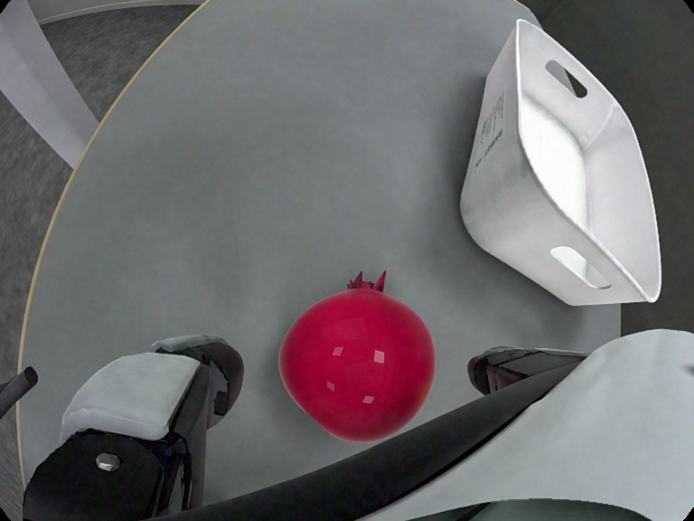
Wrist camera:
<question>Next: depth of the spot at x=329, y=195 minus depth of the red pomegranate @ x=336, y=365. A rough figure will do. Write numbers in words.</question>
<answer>Nine centimetres.</answer>
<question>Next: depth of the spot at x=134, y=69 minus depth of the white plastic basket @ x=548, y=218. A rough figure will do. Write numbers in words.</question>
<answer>Eighty-nine centimetres.</answer>
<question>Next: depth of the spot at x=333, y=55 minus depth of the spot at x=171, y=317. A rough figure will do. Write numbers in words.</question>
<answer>Eight centimetres.</answer>
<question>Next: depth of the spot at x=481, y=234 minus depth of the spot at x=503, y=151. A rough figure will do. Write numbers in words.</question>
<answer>Five centimetres.</answer>
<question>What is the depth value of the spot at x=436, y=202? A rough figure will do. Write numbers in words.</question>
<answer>Twenty-two centimetres.</answer>
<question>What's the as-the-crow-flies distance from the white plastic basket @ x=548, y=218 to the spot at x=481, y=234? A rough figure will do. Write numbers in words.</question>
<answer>Six centimetres.</answer>
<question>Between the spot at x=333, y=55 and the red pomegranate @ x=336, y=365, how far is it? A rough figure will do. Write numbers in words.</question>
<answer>Twenty-eight centimetres.</answer>
